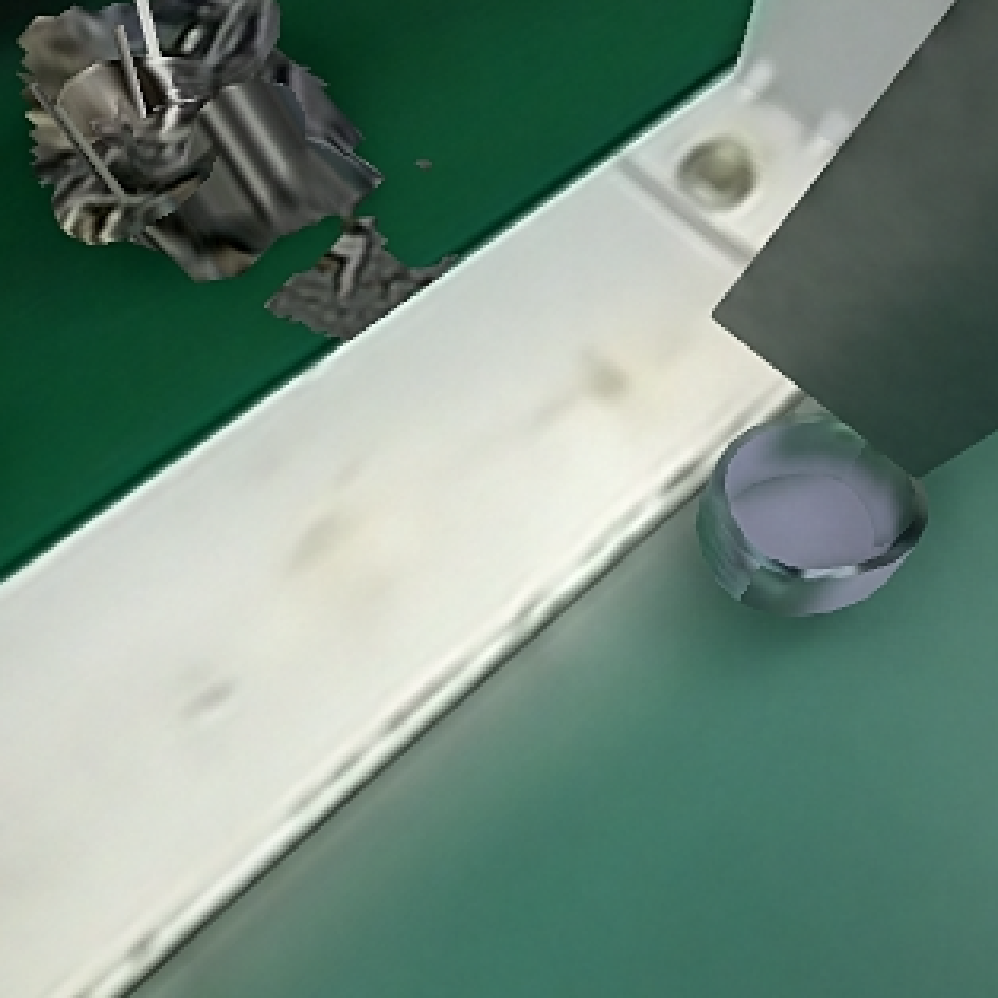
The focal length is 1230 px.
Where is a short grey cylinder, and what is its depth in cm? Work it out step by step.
Position in the image: (824, 494)
Endpoints: (718, 458), (886, 581)
Size in the image = sqrt((886 - 718)**2 + (581 - 458)**2) = 208 px
Physical size ~ 2.6 cm
Distance = focal length * physical size / size in the image = 1230 * 2.6 / 208 = 15.4 cm
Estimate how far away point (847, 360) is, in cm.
9.6
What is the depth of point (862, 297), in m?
0.09
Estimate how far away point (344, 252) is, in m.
0.19
